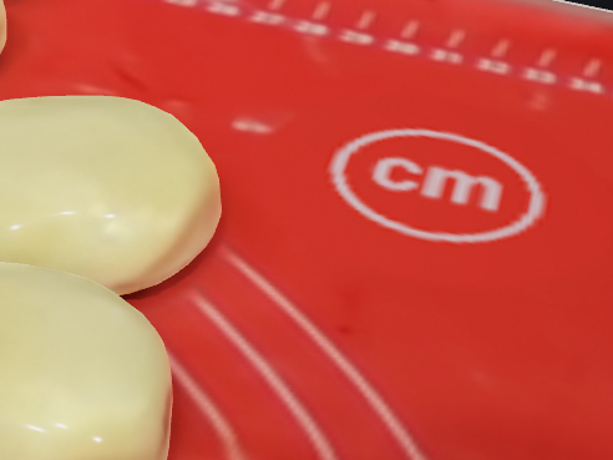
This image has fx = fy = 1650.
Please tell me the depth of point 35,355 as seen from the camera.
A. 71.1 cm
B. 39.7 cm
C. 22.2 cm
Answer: C.
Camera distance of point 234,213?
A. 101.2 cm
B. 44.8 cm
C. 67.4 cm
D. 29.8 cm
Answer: D.
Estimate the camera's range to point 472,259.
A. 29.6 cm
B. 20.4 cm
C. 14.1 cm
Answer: A.
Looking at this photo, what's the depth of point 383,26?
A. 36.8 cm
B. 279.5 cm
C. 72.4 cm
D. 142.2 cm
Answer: A.
